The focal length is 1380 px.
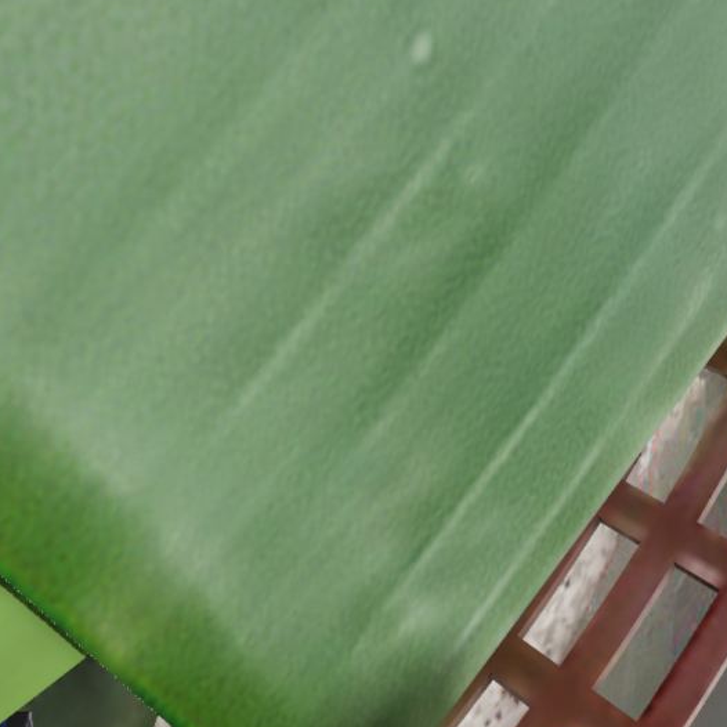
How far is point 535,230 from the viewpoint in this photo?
142 millimetres

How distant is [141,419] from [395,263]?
0.098 feet

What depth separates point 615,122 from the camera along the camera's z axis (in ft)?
0.479

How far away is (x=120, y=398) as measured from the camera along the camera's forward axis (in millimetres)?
111

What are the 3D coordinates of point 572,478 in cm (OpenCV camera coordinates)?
(2.4, 1.3, 16.3)

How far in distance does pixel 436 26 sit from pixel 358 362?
1.25 inches

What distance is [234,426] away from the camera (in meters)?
0.121

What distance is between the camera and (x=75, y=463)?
110mm

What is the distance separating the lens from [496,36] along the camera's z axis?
12.8cm

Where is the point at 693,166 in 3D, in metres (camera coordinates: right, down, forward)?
(0.038, -0.023, 0.159)

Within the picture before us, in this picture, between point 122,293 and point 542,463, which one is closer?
point 122,293

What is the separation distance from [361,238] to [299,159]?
1.2 cm

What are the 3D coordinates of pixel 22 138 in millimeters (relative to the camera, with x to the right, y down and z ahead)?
(-24, -16, 96)

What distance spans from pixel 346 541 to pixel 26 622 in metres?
0.035

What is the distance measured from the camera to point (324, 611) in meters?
0.139

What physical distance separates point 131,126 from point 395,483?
0.052 metres

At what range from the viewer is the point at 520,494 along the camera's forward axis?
0.513 feet

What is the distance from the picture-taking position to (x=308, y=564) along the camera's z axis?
0.442 feet

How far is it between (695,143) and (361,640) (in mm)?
68
